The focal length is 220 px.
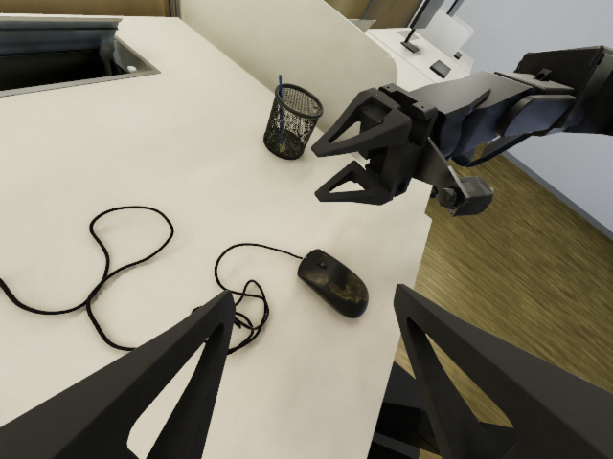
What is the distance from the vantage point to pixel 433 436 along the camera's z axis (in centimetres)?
45.4

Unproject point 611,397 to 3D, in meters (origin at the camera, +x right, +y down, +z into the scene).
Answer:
(0.057, 0.032, 0.041)

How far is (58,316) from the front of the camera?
19.8 cm

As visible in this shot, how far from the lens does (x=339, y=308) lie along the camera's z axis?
285 mm

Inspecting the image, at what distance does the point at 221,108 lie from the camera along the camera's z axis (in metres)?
0.43

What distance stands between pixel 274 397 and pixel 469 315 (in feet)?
6.20

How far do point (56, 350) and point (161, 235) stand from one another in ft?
0.43

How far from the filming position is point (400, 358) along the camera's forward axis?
1.21 metres

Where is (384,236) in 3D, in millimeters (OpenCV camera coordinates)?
(150, 14, 420)

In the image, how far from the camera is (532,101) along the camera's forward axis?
0.750ft

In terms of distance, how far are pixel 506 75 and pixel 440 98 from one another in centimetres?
14.0

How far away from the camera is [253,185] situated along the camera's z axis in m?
0.36

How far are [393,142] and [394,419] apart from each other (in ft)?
2.24

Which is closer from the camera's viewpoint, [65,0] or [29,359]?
[29,359]

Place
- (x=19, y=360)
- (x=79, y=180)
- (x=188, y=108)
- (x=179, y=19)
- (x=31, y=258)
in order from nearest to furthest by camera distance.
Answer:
(x=19, y=360) → (x=31, y=258) → (x=79, y=180) → (x=188, y=108) → (x=179, y=19)

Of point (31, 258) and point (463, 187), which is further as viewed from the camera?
point (31, 258)

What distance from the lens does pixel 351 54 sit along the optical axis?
411mm

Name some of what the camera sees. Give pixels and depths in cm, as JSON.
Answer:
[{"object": "black mesh pen cup", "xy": [269, 142], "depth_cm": 40.7}, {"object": "black computer mouse", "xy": [349, 299], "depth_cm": 28.5}, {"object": "black mouse cord", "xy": [18, 304], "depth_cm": 18.2}]
